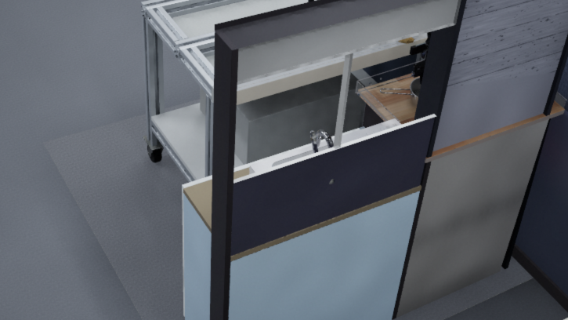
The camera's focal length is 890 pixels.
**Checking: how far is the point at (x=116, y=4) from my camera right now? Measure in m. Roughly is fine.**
Depth: 3.2 meters.

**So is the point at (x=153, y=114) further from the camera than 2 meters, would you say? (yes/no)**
yes

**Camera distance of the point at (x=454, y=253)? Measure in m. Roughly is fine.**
Close to 2.2 meters.

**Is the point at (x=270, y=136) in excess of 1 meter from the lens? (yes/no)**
yes

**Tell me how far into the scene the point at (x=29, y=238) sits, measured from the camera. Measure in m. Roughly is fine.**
Somewhere near 2.3 meters.

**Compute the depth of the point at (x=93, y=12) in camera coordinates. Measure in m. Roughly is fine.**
3.2 meters, roughly.

